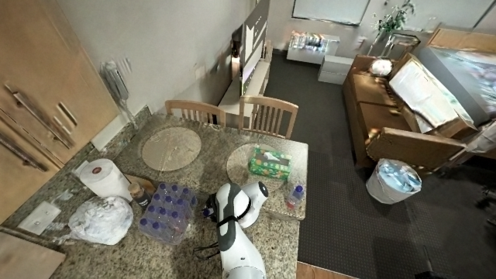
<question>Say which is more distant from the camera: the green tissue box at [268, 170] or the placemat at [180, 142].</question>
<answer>placemat</answer>
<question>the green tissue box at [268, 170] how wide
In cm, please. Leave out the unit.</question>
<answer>14.5</answer>
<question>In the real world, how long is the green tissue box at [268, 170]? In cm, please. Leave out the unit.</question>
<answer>22.5</answer>
